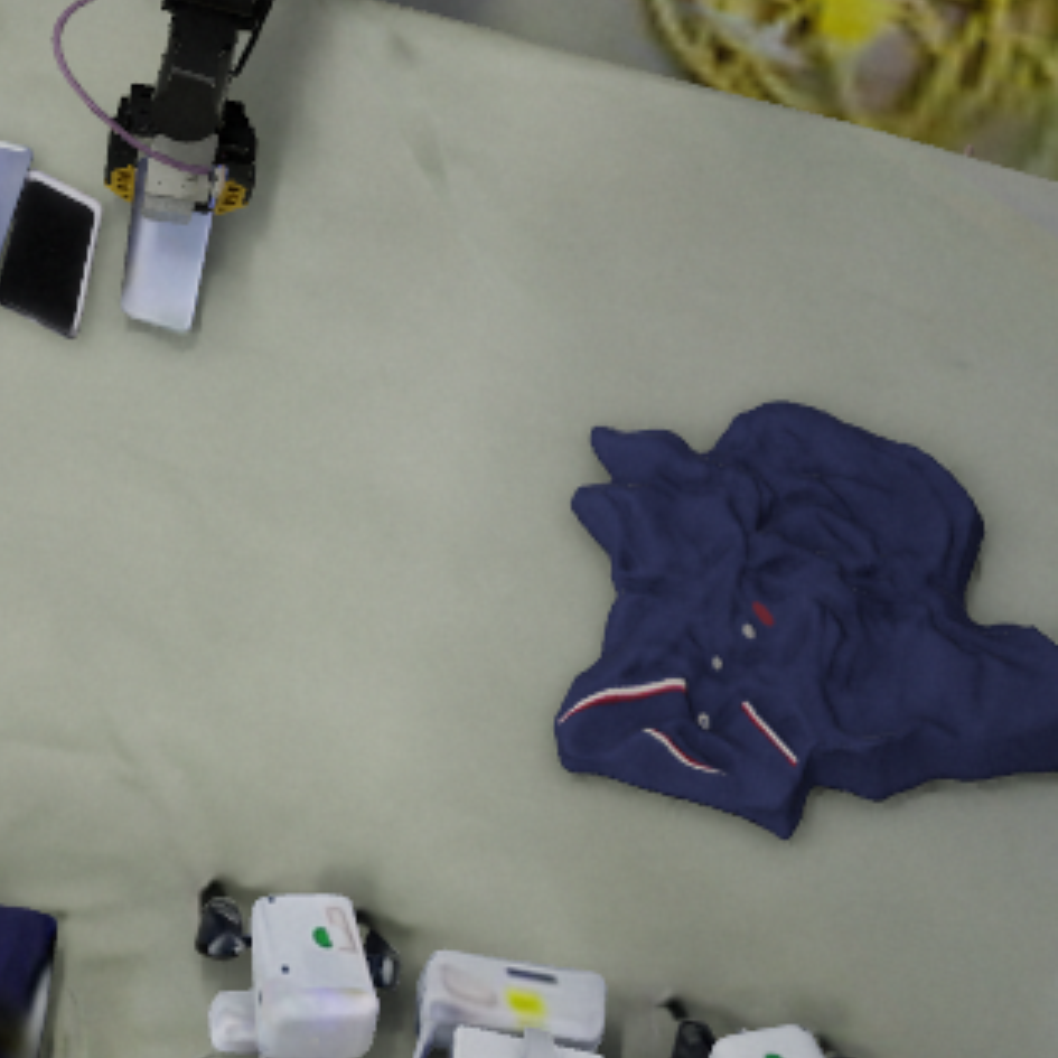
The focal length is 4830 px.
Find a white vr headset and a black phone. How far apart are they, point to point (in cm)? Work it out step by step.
White vr headset: pixel (545, 1039), depth ≈ 372.5 cm
Black phone: pixel (45, 219), depth ≈ 409.5 cm
Gap in the image plane ≈ 76.6 cm
Depth gap = 409.5 - 372.5 = 37.0 cm
Distance = sqrt(gap in the image plane^2 + depth gap^2) = sqrt(76.6^2 + 37.0^2) = 85.1 cm
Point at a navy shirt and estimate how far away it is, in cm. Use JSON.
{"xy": [733, 696], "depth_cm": 396.2}
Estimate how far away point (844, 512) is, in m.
4.048
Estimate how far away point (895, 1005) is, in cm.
387.9
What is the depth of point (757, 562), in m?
4.000
